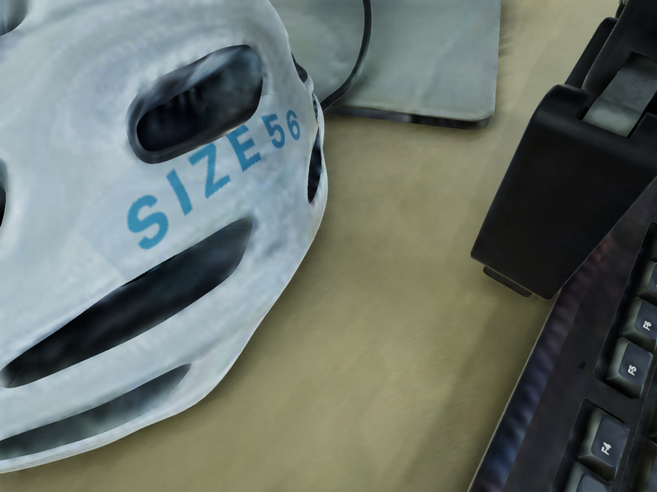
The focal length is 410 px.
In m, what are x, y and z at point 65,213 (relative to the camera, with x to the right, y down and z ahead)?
(-0.059, -0.007, 0.093)

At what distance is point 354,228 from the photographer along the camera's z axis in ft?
0.684

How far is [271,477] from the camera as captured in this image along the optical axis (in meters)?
0.148

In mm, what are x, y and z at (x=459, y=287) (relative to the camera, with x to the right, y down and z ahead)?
(59, 19, 187)

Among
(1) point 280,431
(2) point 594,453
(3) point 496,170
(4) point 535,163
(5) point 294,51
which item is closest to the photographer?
(4) point 535,163

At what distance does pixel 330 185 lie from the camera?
0.740ft

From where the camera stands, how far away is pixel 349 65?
0.273 meters

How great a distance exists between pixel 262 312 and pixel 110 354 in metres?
0.051

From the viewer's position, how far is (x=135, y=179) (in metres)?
0.102

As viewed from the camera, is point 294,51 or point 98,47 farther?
point 294,51

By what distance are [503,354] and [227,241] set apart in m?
0.119

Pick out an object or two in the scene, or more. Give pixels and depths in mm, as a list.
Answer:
- black cable [368, 29]: 255 mm

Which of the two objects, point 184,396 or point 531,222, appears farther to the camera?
point 184,396

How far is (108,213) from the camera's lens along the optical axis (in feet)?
0.322

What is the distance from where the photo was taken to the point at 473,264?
0.193 m

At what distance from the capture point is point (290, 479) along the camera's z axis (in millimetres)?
148

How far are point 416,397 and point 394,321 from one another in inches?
1.28

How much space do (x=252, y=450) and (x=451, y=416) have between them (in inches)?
2.98
